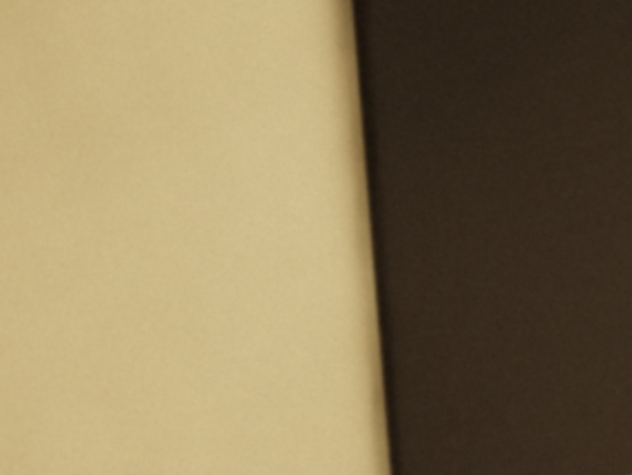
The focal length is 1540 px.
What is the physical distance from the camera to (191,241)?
162 mm

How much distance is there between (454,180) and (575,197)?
0.083 ft

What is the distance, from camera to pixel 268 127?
0.16 metres

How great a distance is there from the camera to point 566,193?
0.643 feet

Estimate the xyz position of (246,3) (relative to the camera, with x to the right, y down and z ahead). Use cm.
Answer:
(-0.7, -2.2, 14.6)

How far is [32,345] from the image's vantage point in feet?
0.52

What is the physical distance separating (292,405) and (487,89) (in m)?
0.05

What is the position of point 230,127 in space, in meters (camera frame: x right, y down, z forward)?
(-0.009, -0.011, 0.155)

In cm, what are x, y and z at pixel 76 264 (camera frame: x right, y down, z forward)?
(-2.4, 0.3, 15.4)

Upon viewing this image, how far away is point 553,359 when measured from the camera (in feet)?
0.73

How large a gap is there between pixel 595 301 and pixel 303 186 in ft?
0.22

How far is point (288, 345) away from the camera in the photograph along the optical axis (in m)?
0.18

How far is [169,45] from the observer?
0.14 metres

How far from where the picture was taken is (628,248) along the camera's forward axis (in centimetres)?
21.5

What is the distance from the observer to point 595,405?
0.24 meters
